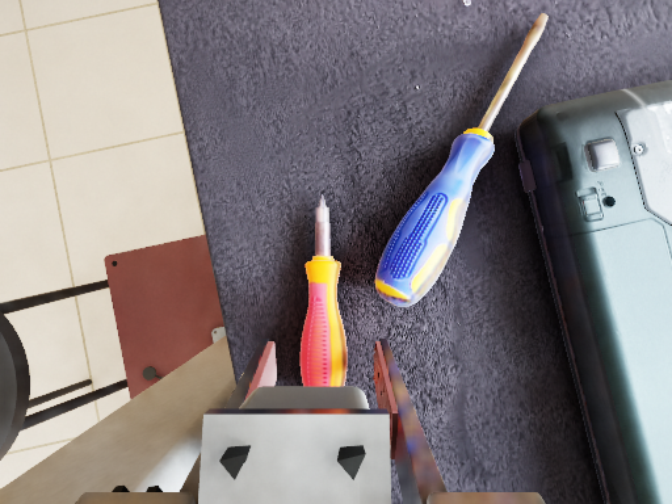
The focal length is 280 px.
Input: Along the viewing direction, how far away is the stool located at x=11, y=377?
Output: Around 44.1 cm.
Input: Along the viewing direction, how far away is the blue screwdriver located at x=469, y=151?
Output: Around 14.7 cm.
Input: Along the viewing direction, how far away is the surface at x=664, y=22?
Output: Around 17.3 cm.
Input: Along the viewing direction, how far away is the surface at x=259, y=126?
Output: Around 16.8 cm.
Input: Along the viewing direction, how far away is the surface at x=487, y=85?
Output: Around 17.0 cm.
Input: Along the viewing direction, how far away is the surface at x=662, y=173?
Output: Around 13.7 cm.
